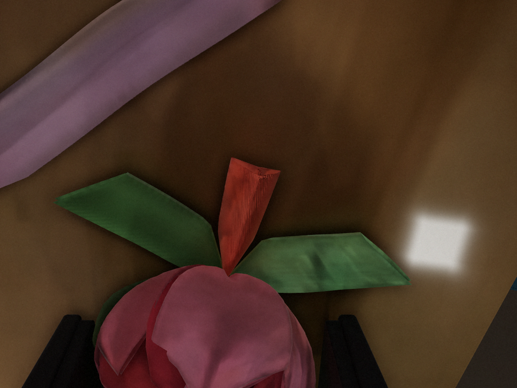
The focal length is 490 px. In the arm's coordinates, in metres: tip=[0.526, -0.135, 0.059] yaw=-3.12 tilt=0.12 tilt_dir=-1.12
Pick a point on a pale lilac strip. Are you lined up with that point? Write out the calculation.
Pale lilac strip: at (0, 149)
Spot straight below the gripper: (213, 340)
Offset right in the picture ≈ -0.049 m
Offset up in the picture ≈ 0.048 m
Picture right, in the arm's axes = (cos(yaw), sin(yaw)) = (cos(-3.12), sin(-3.12)) = (-1.000, -0.022)
Picture up, in the arm's axes = (-sin(yaw), cos(yaw)) = (0.022, -1.000)
Move = offset right * picture right + offset up * picture up = -0.049 * (-1.000, -0.022) + 0.048 * (0.022, -1.000) = (0.050, -0.047) m
Goal = tip + move = (0.526, -0.135) + (0.050, -0.047) = (0.576, -0.182) m
Distance to move = sqrt(0.050^2 + (-0.047)^2) = 0.069 m
Lined up (within 0.02 m)? 0.069 >= 0.02, so no
